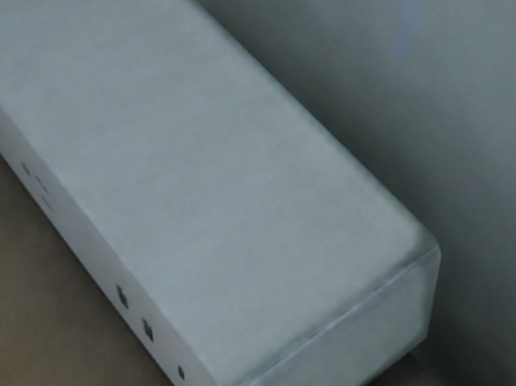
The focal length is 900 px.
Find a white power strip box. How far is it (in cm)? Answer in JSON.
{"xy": [221, 190], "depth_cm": 27.1}
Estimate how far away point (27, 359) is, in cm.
29.6
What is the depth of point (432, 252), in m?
0.265
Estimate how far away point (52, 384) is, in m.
0.292
